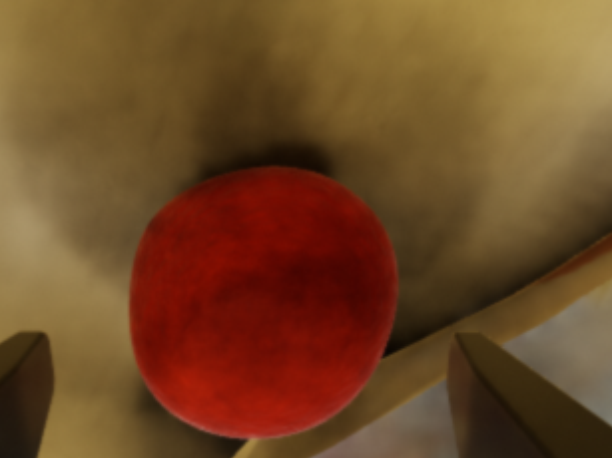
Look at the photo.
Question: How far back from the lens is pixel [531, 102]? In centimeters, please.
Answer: 13.4 cm

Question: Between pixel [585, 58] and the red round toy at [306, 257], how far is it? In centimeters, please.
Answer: 5.7 cm

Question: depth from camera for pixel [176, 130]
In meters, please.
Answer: 0.135 m

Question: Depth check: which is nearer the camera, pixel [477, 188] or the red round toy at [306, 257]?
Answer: The red round toy at [306, 257]

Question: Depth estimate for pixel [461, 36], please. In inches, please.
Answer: 4.9 in

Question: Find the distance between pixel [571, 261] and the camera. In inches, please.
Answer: 6.1 in

